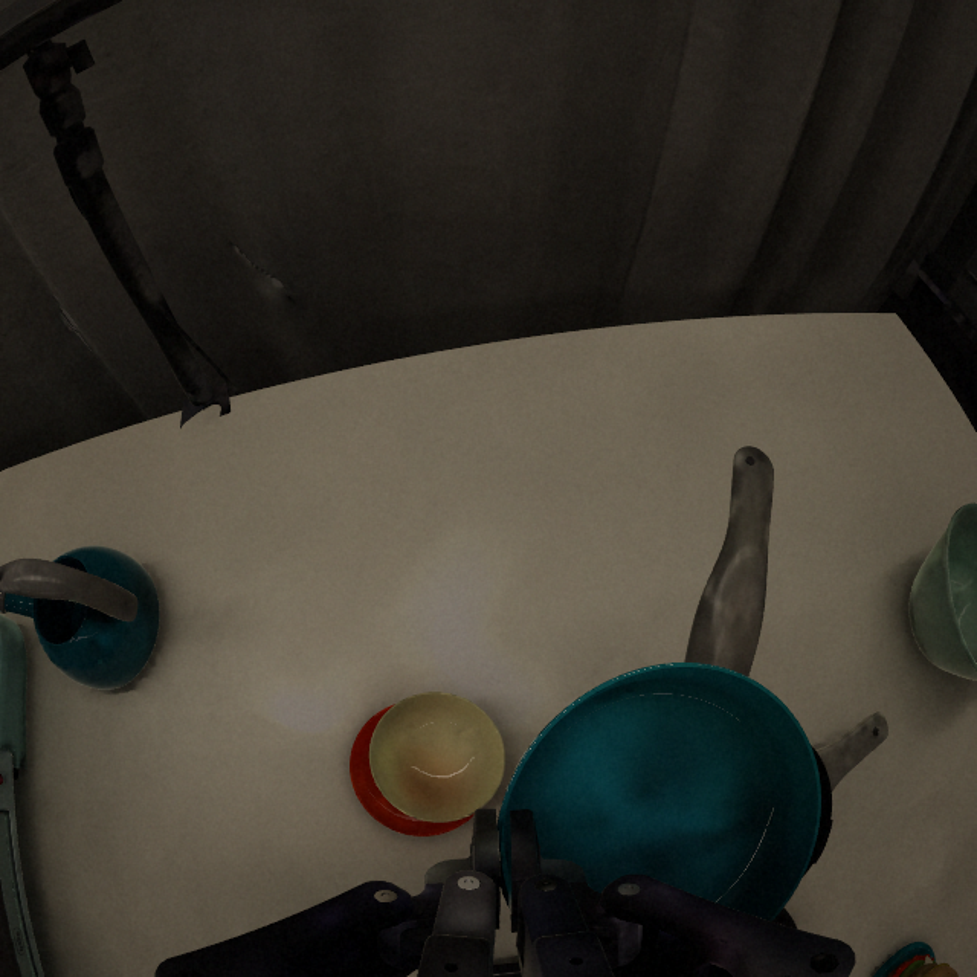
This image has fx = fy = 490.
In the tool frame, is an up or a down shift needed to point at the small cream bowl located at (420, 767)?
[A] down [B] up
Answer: A
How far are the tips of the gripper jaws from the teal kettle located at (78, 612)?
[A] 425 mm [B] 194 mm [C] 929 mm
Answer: A
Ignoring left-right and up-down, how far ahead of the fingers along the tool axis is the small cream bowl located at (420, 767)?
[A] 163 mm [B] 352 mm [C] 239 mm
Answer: A
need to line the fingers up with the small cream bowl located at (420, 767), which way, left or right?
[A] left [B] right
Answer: A
